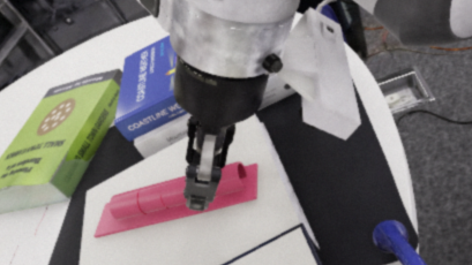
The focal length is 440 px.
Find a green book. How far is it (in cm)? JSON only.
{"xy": [49, 146], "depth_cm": 68.1}
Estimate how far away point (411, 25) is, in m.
0.26
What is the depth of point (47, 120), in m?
0.76
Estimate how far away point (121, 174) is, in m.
0.55
